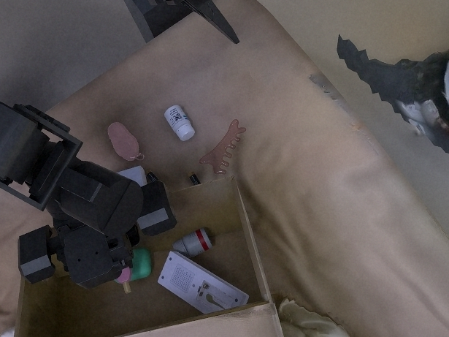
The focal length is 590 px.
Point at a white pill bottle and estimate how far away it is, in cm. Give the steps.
Location: (172, 115)
Edges: (169, 107), (181, 126)
Size in the image = sqrt((181 - 169)**2 + (126 - 107)**2) = 22 px
Actual size ~ 3.4 cm
Distance = focal length * actual size / size in the image = 590 * 3.4 / 22 = 91.2 cm
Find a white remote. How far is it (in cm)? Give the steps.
Location: (181, 273)
Edges: (191, 305), (211, 272)
Size in the image = sqrt((211 - 191)**2 + (305 - 272)**2) = 39 px
Actual size ~ 4.7 cm
Distance = focal length * actual size / size in the image = 590 * 4.7 / 39 = 71.1 cm
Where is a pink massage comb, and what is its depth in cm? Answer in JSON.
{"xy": [209, 158], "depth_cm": 83.5}
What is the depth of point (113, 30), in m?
1.480
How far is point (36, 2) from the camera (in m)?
1.562
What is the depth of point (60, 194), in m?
0.562
